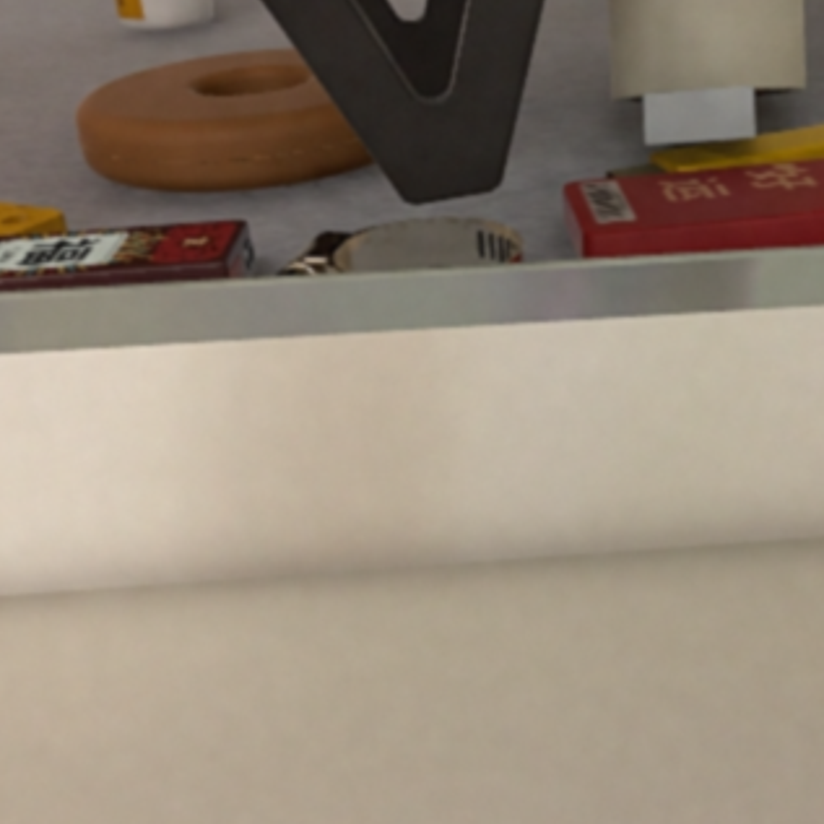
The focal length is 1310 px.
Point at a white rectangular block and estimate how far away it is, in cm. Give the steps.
Location: (692, 115)
Opposite edges: (642, 119), (753, 112)
Size in pixels = sqrt((753 - 642)^2 + (119 - 112)^2) = 111 px
Physical size: about 2.3 cm
Distance = focal length * physical size / size in pixels = 1310 * 2.3 / 111 = 27.1 cm
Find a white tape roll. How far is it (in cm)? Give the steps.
Location: (744, 19)
Opposite edges: (608, 32), (802, 24)
Size in pixels = sqrt((802 - 608)^2 + (32 - 24)^2) = 194 px
Physical size: about 4.7 cm
Distance = focal length * physical size / size in pixels = 1310 * 4.7 / 194 = 31.7 cm
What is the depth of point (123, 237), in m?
0.241
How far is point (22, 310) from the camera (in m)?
0.139
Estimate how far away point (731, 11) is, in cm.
30.4
